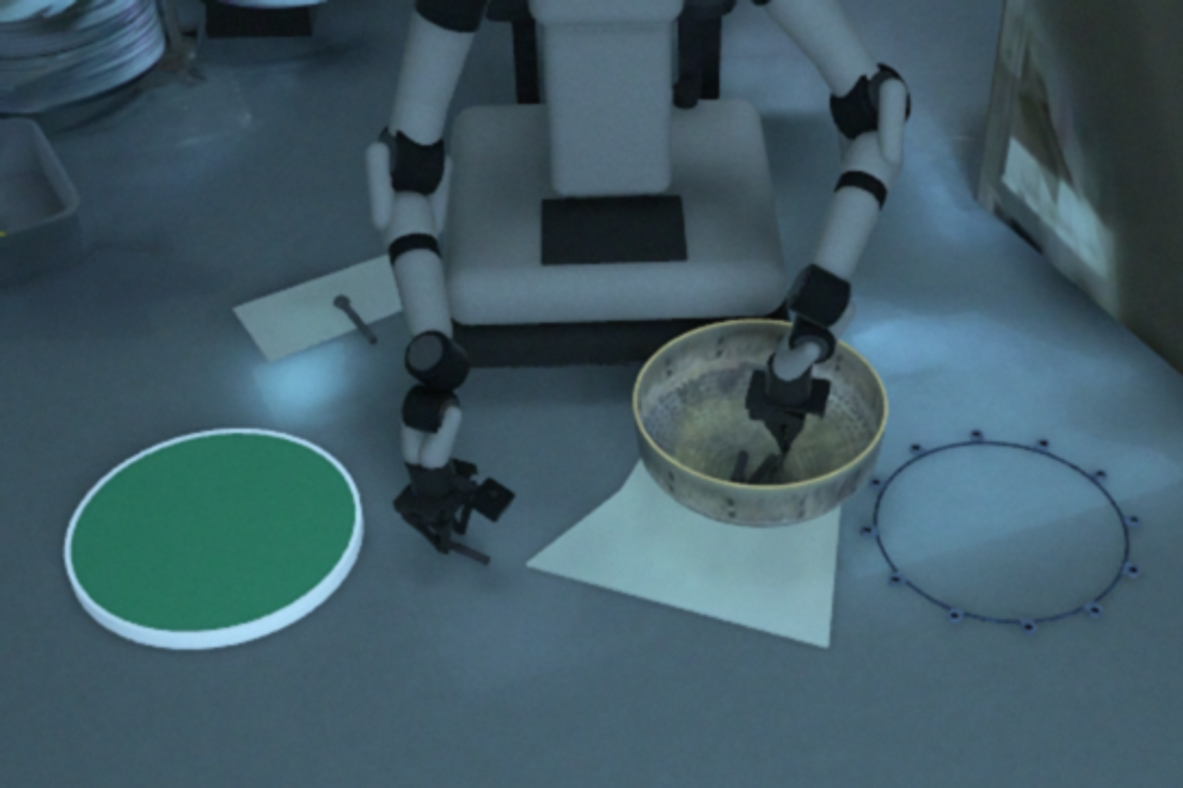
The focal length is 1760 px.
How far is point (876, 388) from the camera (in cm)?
232.2
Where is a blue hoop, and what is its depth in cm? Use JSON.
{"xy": [973, 440], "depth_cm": 243.4}
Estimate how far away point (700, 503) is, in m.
2.202
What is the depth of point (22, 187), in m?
2.857
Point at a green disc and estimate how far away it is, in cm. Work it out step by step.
Location: (241, 557)
Endpoints: (69, 575), (359, 502)
Size in the image = √((359 − 69)² + (575 − 502)²) = 299 px
Real size ≈ 36.9 cm
Distance = focal length × real size / size in the image = 1760 × 36.9 / 299 = 217.2 cm
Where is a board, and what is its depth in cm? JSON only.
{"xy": [306, 301], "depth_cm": 264.8}
